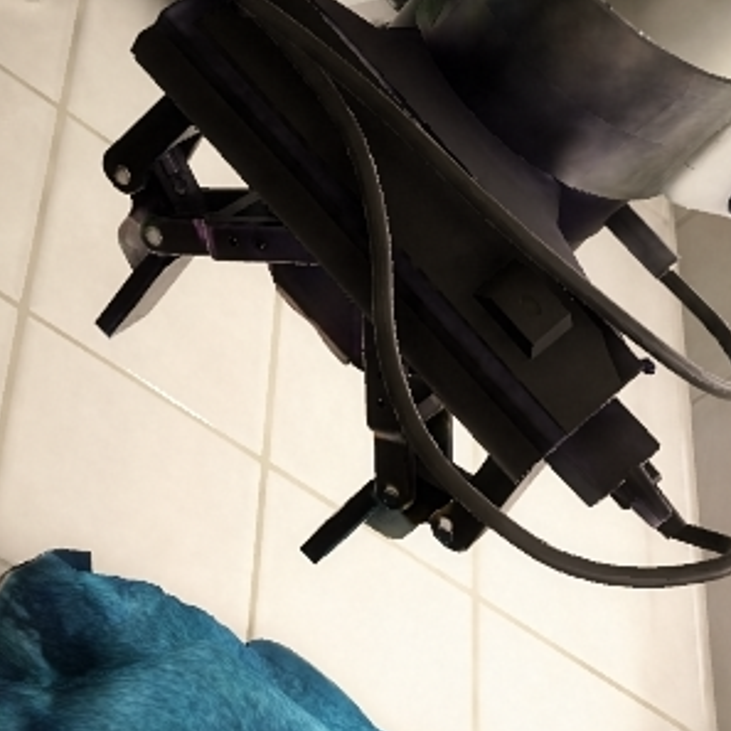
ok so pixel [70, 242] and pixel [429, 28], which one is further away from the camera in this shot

pixel [70, 242]

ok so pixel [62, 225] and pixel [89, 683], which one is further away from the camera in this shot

pixel [62, 225]

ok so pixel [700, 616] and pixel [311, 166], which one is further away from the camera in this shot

pixel [700, 616]

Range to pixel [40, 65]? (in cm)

around 90.5cm

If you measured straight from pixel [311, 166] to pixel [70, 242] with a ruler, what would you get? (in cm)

around 35.3cm

